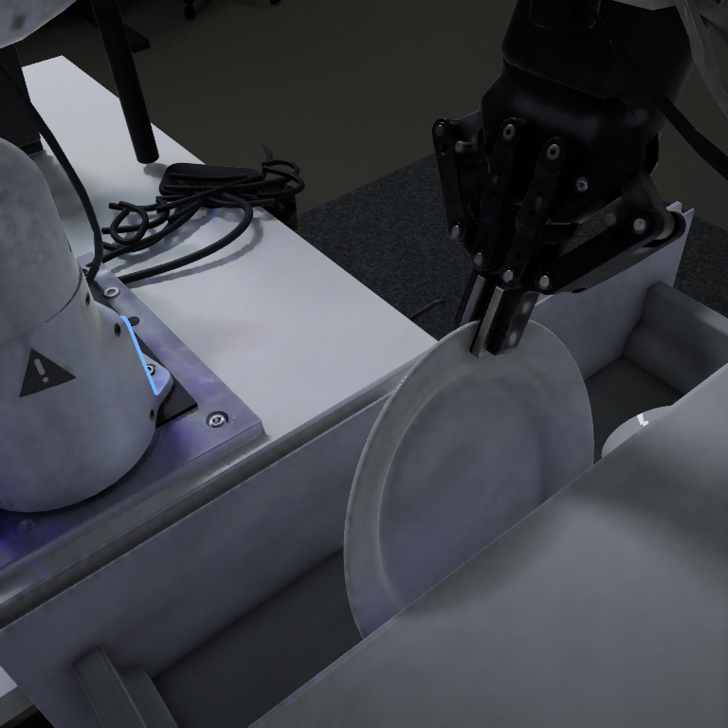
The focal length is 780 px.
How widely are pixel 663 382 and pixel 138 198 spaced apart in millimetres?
579

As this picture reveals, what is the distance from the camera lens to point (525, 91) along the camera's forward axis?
1.082ft

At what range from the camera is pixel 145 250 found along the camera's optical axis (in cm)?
78.8

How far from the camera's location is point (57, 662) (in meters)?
0.45

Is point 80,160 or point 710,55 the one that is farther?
point 80,160

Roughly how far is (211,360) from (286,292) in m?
0.11

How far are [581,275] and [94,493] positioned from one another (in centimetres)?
38.3

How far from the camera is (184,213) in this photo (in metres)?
0.81

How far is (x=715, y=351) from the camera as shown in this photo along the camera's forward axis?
638mm

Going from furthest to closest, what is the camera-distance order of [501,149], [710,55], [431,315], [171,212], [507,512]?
[431,315]
[171,212]
[507,512]
[501,149]
[710,55]

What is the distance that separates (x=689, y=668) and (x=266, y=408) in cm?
38.9

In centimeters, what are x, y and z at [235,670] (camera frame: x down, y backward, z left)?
(20.5, -51.8, 8.6)

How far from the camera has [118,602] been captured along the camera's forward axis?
17.83 inches

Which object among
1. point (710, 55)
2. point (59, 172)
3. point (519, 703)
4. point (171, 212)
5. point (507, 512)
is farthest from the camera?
point (59, 172)

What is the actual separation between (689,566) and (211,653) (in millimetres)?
329

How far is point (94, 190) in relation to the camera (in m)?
0.88

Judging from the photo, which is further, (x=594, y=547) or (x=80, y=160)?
(x=80, y=160)

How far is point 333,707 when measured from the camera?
0.997ft

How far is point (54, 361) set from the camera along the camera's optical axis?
488 mm

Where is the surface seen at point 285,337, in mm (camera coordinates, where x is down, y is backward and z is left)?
(-23, -684, 69)

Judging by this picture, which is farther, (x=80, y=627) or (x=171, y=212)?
(x=171, y=212)

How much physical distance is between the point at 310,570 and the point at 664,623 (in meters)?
0.30

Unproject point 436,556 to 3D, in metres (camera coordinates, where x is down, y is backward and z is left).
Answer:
(0.098, -0.395, -0.037)
